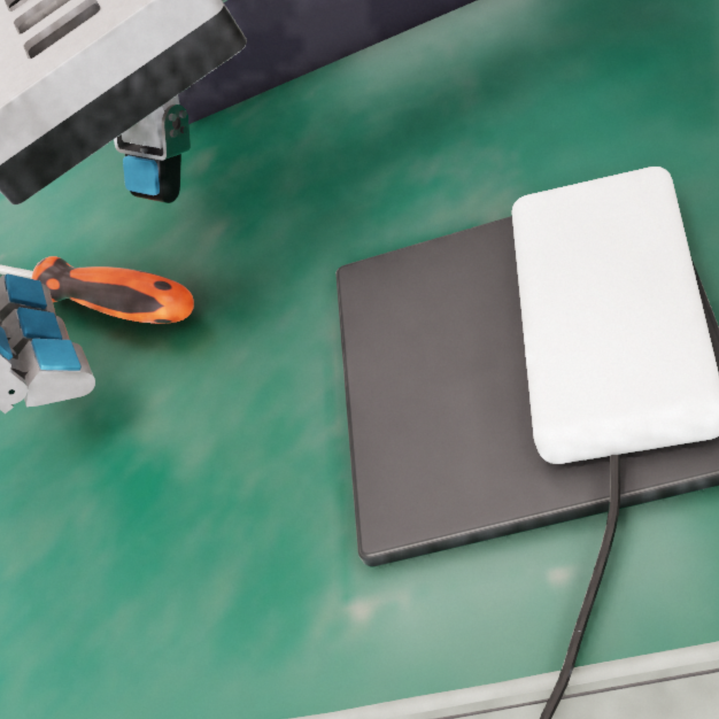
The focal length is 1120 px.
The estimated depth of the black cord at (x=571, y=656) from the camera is 0.404 metres.
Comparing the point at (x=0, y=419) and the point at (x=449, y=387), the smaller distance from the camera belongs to the point at (x=449, y=387).
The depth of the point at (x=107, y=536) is 0.517 metres.
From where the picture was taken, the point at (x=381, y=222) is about 0.591 metres away.
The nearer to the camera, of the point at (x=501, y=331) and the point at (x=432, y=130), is the point at (x=501, y=331).
